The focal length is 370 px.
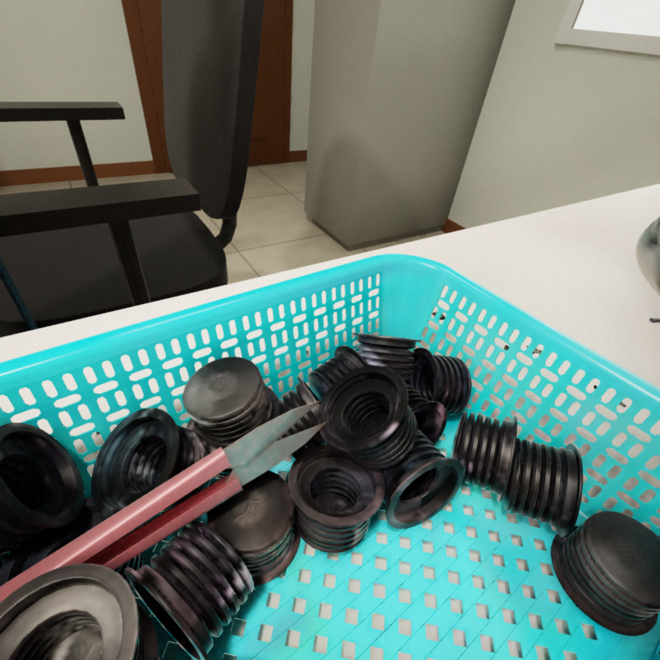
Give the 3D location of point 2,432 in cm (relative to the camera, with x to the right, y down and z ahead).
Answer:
(-10.3, 3.2, 11.8)

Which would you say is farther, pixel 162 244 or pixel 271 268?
pixel 271 268

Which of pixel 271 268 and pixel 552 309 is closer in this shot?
pixel 552 309

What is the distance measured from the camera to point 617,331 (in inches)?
11.68

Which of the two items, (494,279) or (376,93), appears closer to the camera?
(494,279)

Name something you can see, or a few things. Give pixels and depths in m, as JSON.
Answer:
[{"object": "turquoise basket", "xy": [418, 291], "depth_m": 0.220}, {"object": "red handled thread snips", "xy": [245, 466], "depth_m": 0.132}, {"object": "bellows", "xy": [363, 429], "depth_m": 0.163}]

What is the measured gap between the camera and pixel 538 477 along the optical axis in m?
0.150

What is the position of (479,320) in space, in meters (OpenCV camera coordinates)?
(0.116, -0.007, 0.290)

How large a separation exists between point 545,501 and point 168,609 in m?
0.138

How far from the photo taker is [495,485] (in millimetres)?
158

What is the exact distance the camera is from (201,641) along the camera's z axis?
105mm

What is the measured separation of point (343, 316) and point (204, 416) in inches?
6.14

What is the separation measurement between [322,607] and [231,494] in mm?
58

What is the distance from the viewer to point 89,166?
37.61 inches

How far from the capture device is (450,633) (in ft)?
0.433

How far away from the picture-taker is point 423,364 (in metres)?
0.206

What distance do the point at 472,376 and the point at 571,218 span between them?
1.314ft

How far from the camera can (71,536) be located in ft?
0.427
